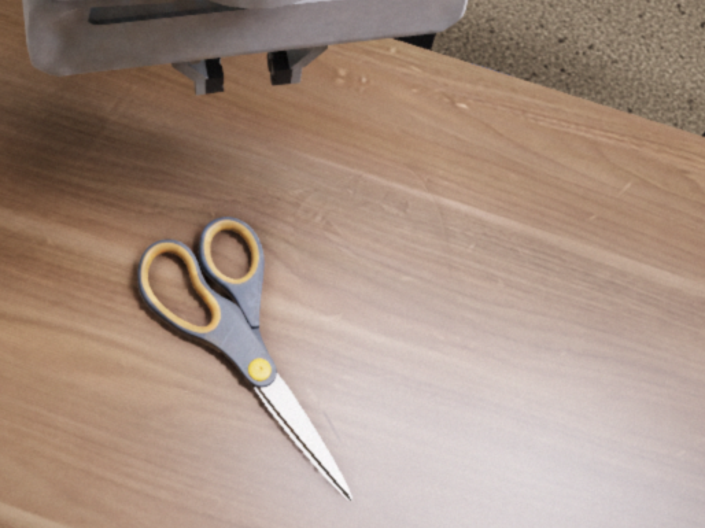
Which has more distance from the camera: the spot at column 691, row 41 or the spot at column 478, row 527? The spot at column 691, row 41.
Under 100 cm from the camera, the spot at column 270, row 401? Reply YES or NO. YES.
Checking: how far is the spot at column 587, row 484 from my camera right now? 65.0 cm.
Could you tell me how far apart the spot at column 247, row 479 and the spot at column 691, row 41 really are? 144.0 cm.
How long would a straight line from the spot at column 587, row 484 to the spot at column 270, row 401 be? 19.9 cm.
